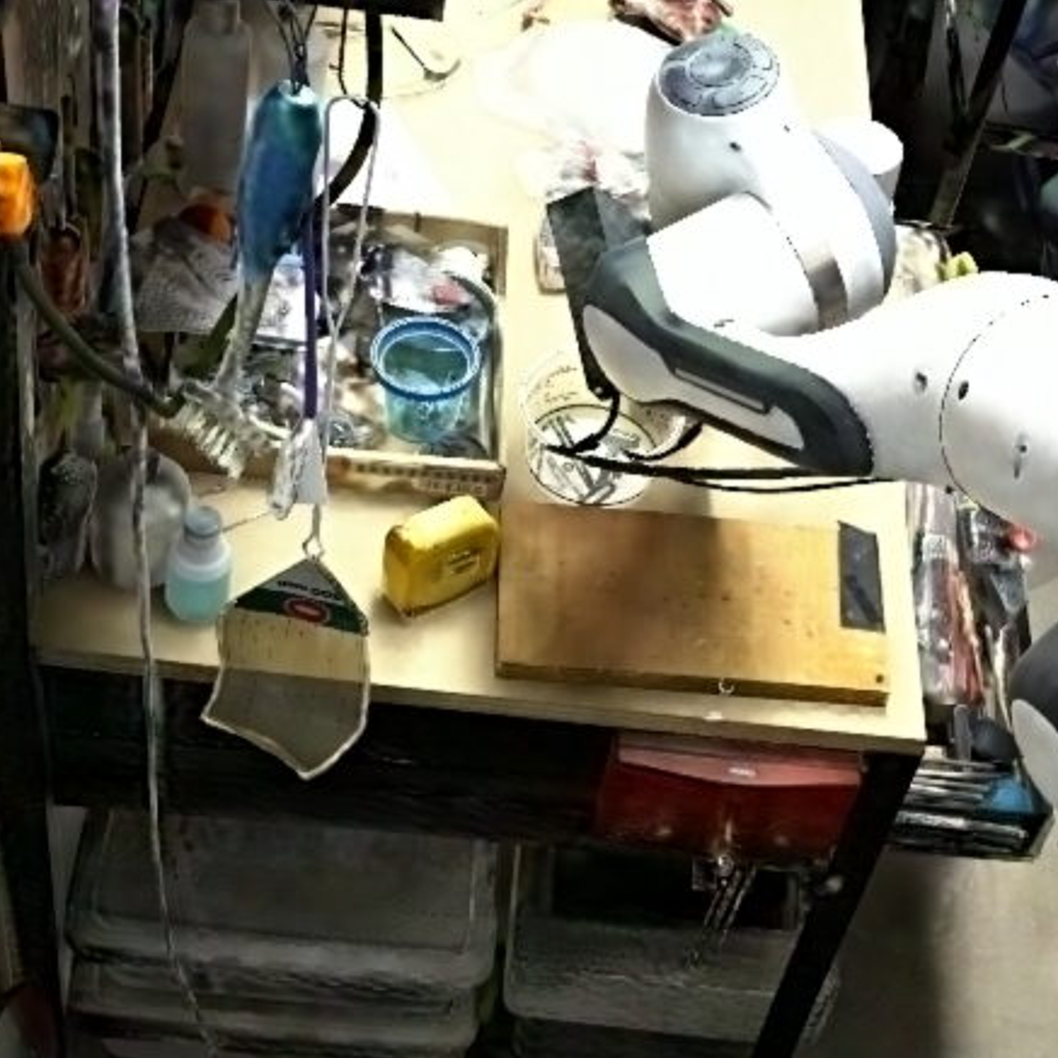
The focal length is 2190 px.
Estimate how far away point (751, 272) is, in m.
1.201
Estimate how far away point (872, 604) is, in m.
1.506
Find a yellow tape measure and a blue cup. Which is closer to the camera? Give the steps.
Yellow tape measure: at (427, 570), depth ≈ 142.0 cm
Blue cup: at (437, 381), depth ≈ 157.8 cm
Depths: 142.0 < 157.8
Closer: yellow tape measure
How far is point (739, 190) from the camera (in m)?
1.245
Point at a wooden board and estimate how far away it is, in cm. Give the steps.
Position in the image: (572, 584)
Edges: (496, 590), (883, 615)
Size in the image = √((883 − 496)² + (615 − 590)²) = 388 px
Physical size ≈ 26.5 cm
Distance from the camera = focal length × physical size / size in the image = 2190 × 26.5 / 388 = 149.6 cm
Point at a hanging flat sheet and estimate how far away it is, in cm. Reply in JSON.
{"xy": [277, 703], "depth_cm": 138.0}
